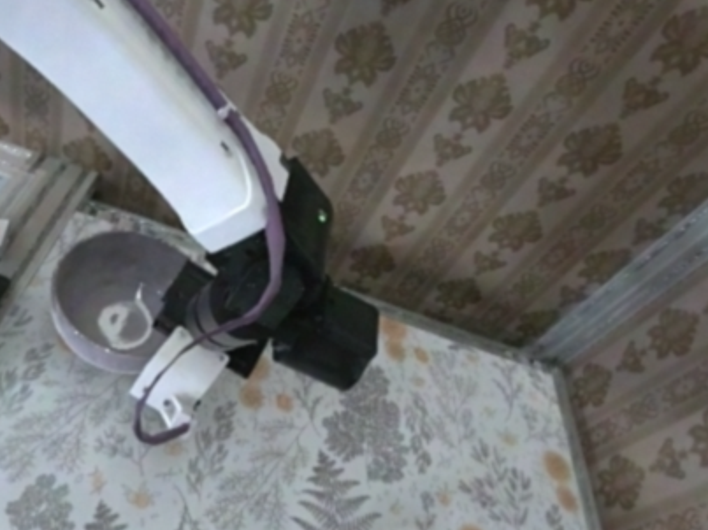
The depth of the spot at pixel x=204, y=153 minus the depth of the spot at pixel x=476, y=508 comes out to -362 mm.
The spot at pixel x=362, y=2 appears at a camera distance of 567 mm.
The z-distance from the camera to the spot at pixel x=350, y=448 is 616 mm.
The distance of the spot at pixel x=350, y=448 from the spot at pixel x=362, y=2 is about 473 mm.
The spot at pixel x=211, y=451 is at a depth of 540 mm.
